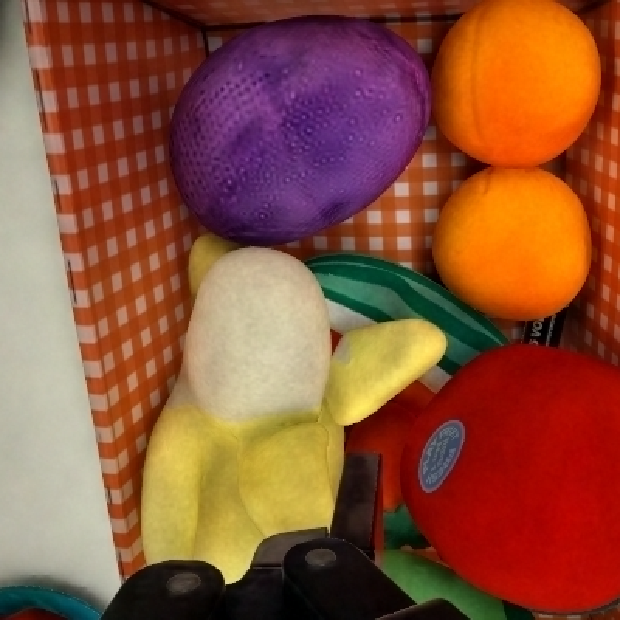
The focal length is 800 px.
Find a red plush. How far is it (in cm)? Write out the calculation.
Location: (513, 444)
Opposite edges: (484, 590), (599, 359)
Apparent span = sqrt((599 - 484)^2 + (590 - 359)^2) = 258 px
Actual span ≈ 7.3 cm
Distance from the camera = focal length * actual span / apparent span = 800 * 7.3 / 258 = 22.6 cm
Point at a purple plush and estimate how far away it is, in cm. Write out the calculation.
Location: (282, 92)
Opposite edges: (175, 185), (423, 61)
Apparent span = sqrt((423 - 175)^2 + (185 - 61)^2) = 277 px
Actual span ≈ 8.5 cm
Distance from the camera = focal length * actual span / apparent span = 800 * 8.5 / 277 = 24.5 cm
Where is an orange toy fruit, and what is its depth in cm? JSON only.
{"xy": [516, 55], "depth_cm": 23.9}
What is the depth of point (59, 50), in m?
0.206
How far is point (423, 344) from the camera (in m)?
0.242
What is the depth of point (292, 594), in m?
0.108
